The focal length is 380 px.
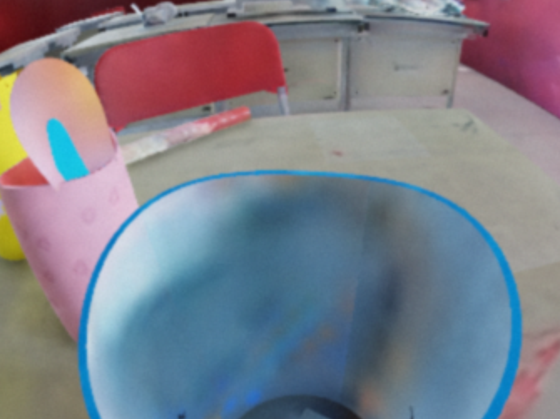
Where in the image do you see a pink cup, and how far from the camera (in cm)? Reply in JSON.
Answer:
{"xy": [74, 207], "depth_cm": 13.6}

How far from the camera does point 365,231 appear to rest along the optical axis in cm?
8.3

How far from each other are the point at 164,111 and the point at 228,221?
2.768 ft

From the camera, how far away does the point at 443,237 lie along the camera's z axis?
6.5 centimetres

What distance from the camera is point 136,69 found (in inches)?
30.93

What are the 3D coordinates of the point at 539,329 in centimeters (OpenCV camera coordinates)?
(13.9, 6.6, 16.1)

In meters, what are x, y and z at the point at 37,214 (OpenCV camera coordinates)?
(-0.098, 0.002, 0.130)

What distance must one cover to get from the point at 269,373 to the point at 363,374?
3.6 centimetres

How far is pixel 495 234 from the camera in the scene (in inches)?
8.99

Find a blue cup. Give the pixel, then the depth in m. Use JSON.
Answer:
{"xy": [335, 306], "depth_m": 0.104}

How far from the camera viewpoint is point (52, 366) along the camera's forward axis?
0.165m

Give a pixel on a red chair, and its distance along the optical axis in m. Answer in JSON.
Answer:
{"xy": [184, 72], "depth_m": 0.845}

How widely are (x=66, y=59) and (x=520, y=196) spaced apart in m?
1.566

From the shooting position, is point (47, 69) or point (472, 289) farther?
point (47, 69)

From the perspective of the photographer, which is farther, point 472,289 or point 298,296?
point 298,296

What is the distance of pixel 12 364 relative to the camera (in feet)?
0.538

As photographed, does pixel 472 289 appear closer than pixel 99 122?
Yes

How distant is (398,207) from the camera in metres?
0.073

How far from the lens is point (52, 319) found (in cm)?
19.2

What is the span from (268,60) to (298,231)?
0.889 metres
